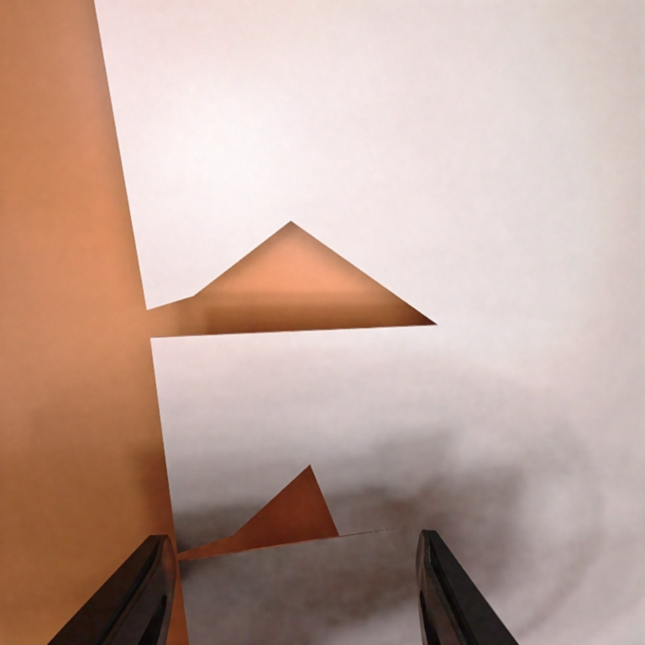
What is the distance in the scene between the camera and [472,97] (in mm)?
67

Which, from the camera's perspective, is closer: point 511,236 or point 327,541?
point 511,236

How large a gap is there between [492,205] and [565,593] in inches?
5.80

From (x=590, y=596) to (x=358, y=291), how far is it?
0.15 metres

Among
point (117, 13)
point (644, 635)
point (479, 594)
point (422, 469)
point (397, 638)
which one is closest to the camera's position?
point (117, 13)

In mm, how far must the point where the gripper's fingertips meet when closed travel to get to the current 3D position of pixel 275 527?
40

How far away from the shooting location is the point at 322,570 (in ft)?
0.35

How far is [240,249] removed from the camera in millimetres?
69

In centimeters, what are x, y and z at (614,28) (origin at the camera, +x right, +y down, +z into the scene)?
(5.0, -5.0, 6.7)

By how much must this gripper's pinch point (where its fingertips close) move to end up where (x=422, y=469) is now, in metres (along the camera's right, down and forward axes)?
(0.031, -0.020, 0.005)

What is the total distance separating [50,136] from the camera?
0.08 meters

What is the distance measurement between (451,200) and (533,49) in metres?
0.03

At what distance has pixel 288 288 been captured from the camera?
101 mm

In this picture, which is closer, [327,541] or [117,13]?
[117,13]

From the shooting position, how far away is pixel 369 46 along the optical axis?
0.06 m

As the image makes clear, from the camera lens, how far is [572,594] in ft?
0.47

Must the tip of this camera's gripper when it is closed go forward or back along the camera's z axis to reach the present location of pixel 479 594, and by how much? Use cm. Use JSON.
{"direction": "back", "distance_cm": 2.2}

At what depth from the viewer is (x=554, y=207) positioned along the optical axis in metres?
0.08

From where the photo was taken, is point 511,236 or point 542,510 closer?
point 511,236

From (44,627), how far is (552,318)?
18.9 centimetres

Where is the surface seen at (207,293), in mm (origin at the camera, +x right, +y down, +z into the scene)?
(-29, -7, 98)

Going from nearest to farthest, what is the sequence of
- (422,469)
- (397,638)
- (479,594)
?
(479,594) < (422,469) < (397,638)

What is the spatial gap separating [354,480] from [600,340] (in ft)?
0.23

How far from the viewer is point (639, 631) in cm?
16.9

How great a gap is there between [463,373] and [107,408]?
0.09 metres

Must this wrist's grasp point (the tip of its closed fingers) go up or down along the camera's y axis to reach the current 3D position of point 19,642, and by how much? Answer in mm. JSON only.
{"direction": "down", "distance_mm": 55}

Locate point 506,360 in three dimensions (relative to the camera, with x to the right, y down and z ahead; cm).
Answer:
(4.3, 0.9, 9.2)
